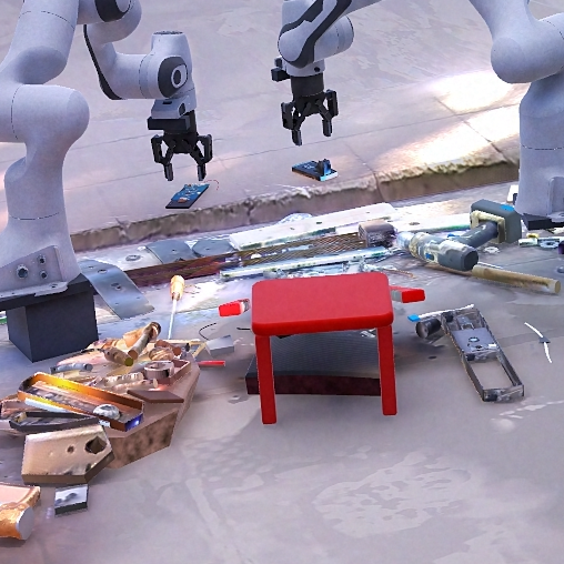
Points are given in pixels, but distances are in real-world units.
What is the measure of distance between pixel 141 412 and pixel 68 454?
0.148 meters

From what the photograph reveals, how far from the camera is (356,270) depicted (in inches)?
164.46

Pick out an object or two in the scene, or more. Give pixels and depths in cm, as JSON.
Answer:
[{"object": "beige angular block", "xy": [52, 464], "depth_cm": 337.8}]

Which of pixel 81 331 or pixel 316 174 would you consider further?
pixel 316 174

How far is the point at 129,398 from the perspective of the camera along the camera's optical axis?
348.2 cm

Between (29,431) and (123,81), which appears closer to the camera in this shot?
(29,431)

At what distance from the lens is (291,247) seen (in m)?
4.311

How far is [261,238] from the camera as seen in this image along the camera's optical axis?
4.373 meters

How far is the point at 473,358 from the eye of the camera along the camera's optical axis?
12.182 ft

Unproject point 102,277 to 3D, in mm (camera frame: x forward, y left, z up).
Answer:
(4174, 376, 10)

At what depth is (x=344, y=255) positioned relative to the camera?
13.880 feet

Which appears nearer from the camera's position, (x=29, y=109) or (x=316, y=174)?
(x=29, y=109)

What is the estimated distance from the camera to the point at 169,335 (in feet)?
12.884

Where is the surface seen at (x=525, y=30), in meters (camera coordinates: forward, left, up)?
(3.854, -0.471, 0.486)

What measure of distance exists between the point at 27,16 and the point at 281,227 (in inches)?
34.54

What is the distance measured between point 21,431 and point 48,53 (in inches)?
30.25

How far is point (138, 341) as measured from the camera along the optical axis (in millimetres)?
3666

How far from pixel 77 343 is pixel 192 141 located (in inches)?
28.43
